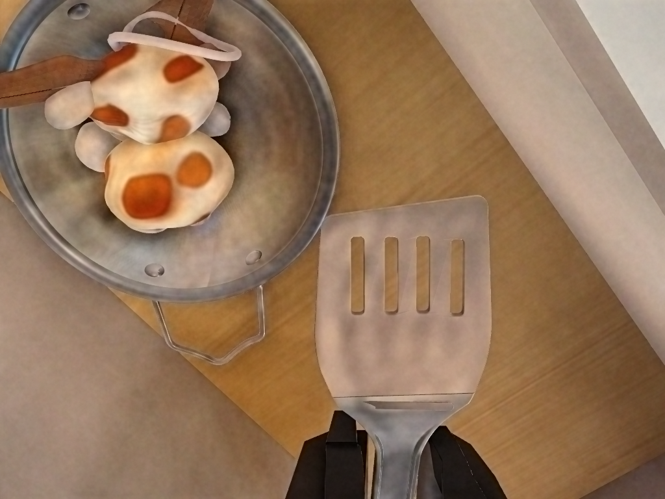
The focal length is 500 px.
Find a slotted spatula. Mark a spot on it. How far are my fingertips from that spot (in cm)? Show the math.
Where the fingertips would meet: pixel (392, 456), depth ≈ 11.9 cm
Slotted spatula: pixel (396, 392), depth ≈ 10.2 cm
Forward = object depth - fingertip depth = 10.2 - 11.9 = -1.7 cm
Right of the fingertips ≈ -0.1 cm
Down from the fingertips ≈ -2.0 cm
Straight-line distance = sqrt(forward^2 + right^2 + down^2) = sqrt((-1.7)^2 + (-0.1)^2 + (-2.0)^2) = 2.6 cm
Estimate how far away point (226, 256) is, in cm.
17.0
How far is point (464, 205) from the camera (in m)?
0.104
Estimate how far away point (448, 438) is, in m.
0.110
